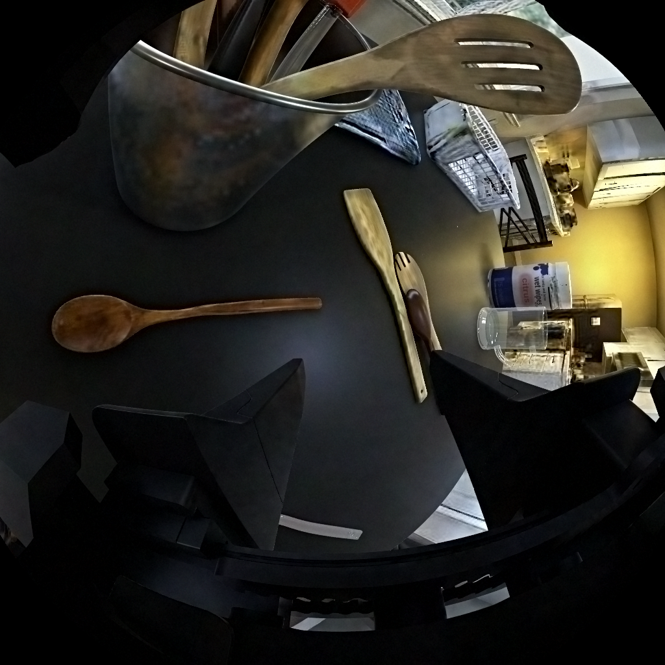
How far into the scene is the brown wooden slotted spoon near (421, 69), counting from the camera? 0.072 metres.
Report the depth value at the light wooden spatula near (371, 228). 0.305 metres.
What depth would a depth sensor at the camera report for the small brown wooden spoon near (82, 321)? 0.130 metres.
